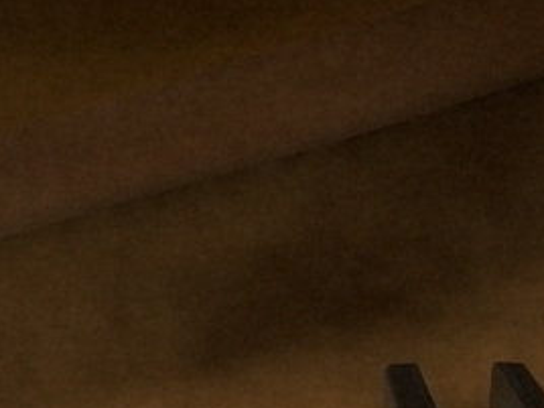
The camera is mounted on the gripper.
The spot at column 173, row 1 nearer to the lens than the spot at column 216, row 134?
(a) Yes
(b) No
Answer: (a)
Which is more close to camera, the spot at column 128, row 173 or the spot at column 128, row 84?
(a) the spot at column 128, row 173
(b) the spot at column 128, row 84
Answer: (b)
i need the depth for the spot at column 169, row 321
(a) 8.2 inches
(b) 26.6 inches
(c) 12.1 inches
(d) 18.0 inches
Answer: (a)
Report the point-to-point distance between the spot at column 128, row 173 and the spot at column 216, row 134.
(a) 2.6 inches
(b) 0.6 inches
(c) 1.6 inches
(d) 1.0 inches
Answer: (d)
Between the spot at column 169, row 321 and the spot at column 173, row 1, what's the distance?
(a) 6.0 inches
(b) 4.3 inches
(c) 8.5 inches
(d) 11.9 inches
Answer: (b)
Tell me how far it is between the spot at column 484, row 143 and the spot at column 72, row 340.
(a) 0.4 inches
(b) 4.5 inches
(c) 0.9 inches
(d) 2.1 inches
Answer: (b)
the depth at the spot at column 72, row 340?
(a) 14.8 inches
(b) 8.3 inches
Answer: (b)
